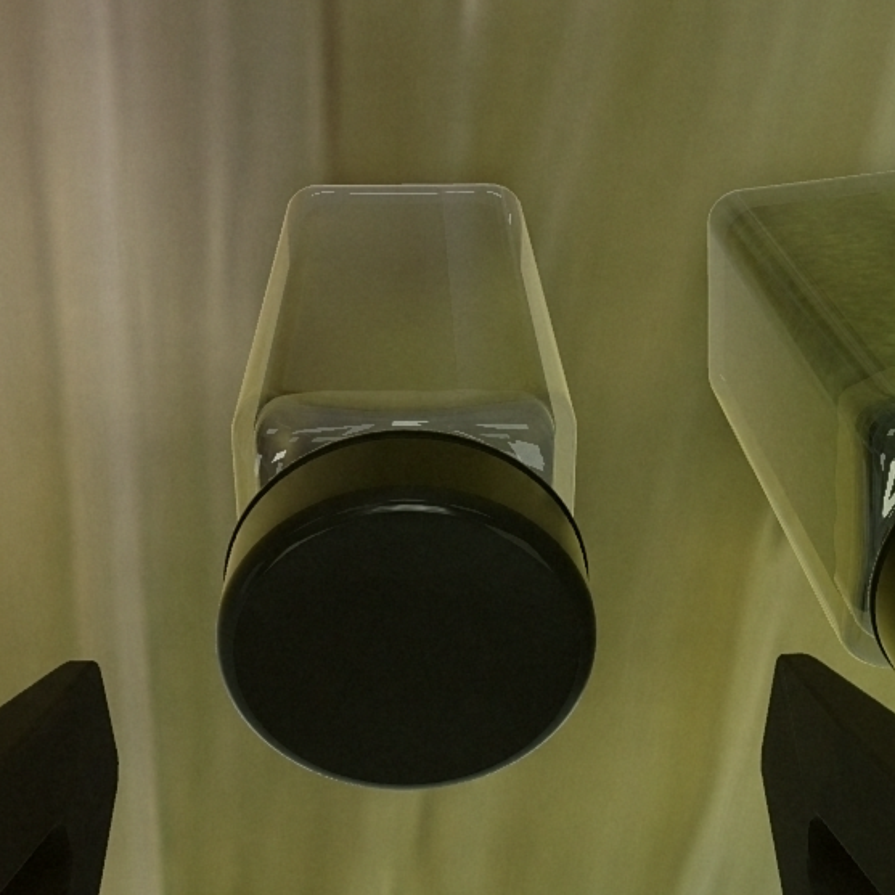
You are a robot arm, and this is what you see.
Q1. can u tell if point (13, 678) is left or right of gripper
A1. left

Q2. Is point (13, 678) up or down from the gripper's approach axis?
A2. down

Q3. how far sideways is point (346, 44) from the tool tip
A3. left 0.016 m

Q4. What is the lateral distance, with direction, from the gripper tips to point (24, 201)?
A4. left 0.074 m

